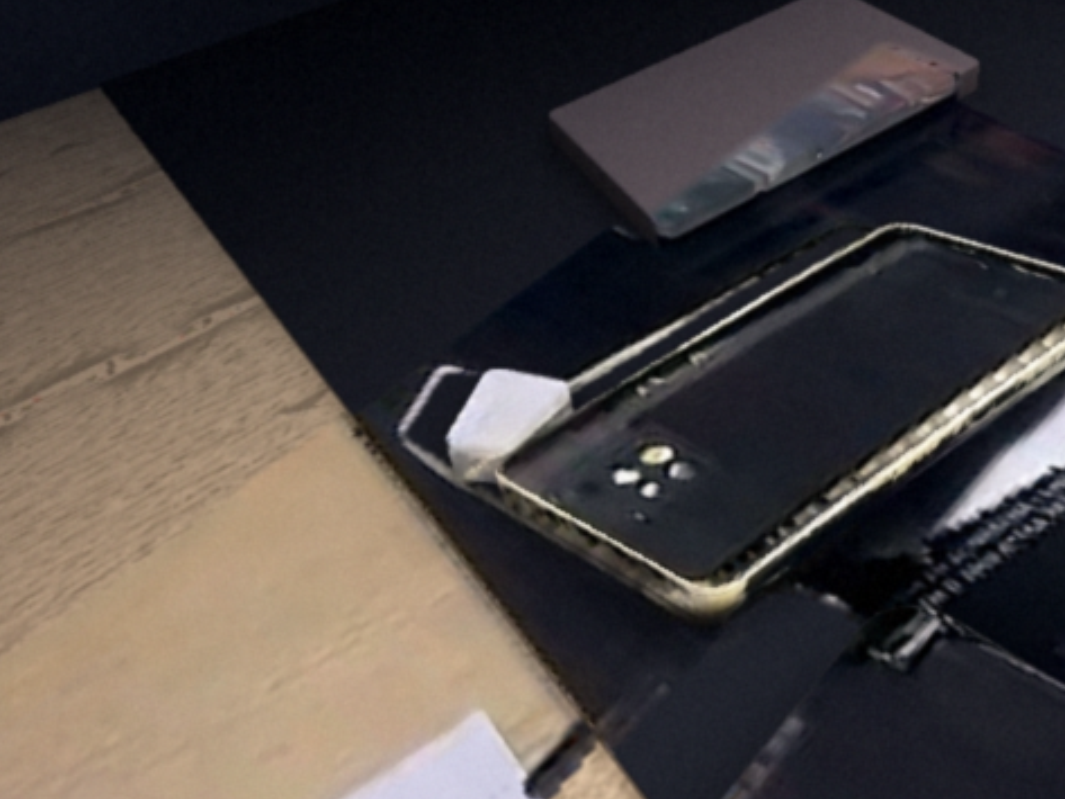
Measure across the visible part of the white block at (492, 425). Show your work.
Physical span ≈ 3.9 cm
Edge pixels: (452, 464), (547, 375)
Span in pixels = √((547 - 452)² + (464 - 375)²) = 130 px
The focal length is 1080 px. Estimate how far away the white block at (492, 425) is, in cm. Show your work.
Distance = focal length · physical span / span in pixels = 1080 · 3.9 / 130 = 32.4 cm
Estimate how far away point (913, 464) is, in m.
0.29
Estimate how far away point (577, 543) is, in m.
0.29
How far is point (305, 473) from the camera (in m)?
0.33
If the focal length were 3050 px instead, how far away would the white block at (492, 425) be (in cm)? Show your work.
Distance = focal length · physical span / span in pixels = 3050 · 3.9 / 130 = 91.5 cm
